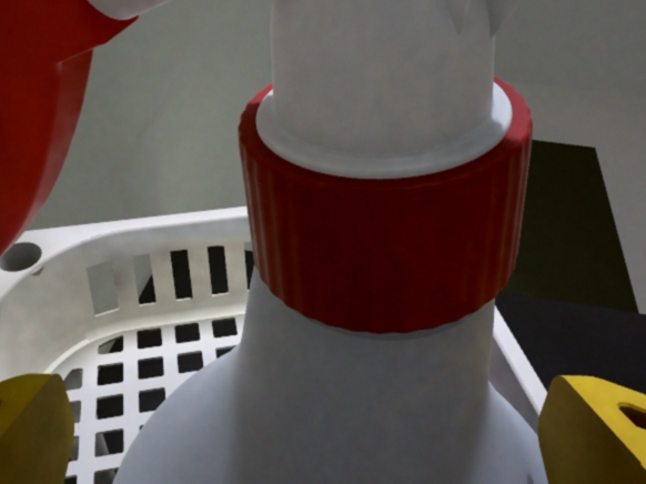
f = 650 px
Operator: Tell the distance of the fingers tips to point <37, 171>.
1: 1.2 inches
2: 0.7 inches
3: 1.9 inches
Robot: 3
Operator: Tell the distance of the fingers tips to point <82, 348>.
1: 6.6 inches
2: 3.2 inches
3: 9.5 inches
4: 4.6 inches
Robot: 1
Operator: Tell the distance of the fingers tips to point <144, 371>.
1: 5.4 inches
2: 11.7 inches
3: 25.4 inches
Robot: 2
